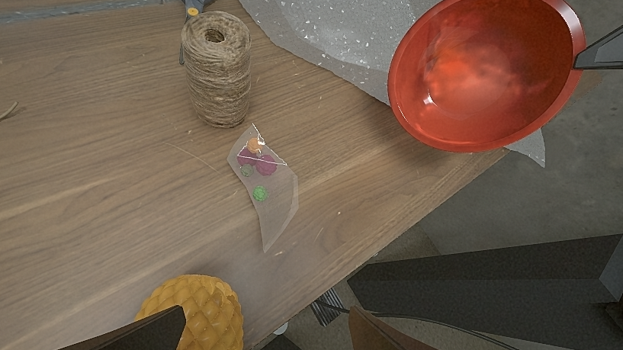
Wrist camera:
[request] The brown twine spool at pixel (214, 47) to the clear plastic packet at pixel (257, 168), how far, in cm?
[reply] 11.9
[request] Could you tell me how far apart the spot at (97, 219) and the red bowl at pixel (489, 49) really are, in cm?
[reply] 46.1
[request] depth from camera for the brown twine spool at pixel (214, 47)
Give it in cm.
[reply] 21.8
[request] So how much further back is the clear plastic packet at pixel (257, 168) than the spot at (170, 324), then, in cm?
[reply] 16.6
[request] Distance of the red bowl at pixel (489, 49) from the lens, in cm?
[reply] 30.8
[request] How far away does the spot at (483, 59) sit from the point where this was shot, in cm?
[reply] 31.3
